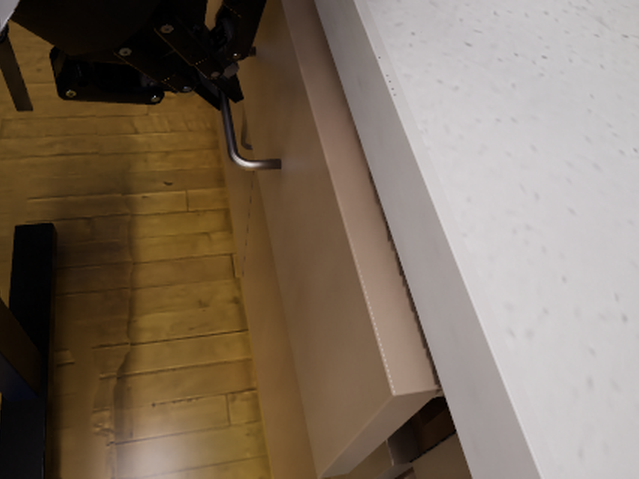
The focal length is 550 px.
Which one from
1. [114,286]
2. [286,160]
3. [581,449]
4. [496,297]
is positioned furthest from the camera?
[114,286]

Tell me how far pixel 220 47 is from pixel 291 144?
69 millimetres

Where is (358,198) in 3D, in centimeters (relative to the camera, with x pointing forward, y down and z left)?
(22.5, -1.7, -1.6)

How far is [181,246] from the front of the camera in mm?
1141

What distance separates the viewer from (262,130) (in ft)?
1.248

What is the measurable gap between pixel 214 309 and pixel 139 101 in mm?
797

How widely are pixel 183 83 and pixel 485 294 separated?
8.92 inches

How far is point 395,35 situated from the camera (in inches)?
8.55

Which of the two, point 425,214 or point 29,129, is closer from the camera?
point 425,214

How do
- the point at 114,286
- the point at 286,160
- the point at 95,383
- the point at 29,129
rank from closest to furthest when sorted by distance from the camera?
1. the point at 286,160
2. the point at 95,383
3. the point at 114,286
4. the point at 29,129

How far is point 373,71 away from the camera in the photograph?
8.36 inches

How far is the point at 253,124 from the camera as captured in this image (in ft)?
1.367

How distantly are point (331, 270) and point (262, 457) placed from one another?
79.6 centimetres

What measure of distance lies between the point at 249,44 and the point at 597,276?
0.215m

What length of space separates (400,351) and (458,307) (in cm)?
3.5

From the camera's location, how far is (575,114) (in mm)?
208

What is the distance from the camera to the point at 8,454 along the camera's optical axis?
80.7cm

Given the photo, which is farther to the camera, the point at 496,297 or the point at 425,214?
the point at 425,214

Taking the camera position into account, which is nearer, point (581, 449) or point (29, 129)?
point (581, 449)

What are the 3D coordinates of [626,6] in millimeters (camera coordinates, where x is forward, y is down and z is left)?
(256, -105, -139)

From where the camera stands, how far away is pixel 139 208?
3.850 feet

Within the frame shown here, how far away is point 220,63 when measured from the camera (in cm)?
31.4

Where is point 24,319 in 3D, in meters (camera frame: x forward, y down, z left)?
(0.920, 0.136, 0.501)
